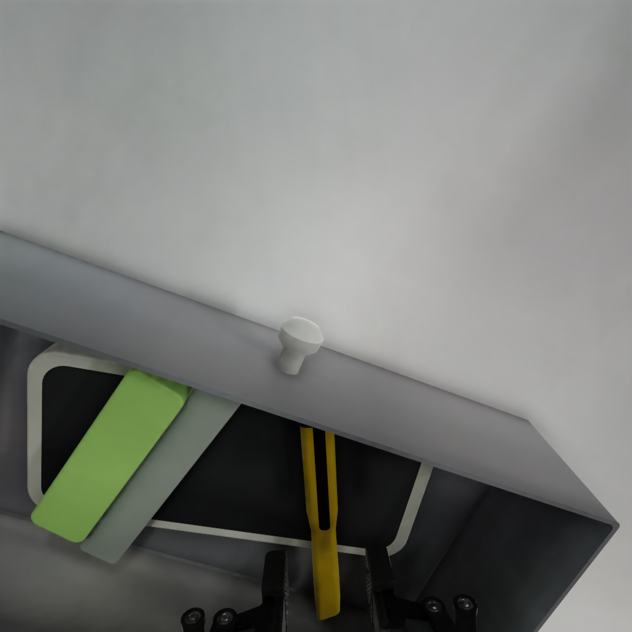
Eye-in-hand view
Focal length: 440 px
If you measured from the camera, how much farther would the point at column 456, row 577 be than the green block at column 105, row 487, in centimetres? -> about 3.9 centimeters
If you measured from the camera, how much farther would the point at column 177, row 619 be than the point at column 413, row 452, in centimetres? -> about 5.8 centimeters
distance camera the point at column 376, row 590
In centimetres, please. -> about 14.9 centimeters
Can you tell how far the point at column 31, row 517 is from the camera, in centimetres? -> about 16.7 centimeters
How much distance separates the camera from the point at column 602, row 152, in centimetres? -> about 15.6 centimeters
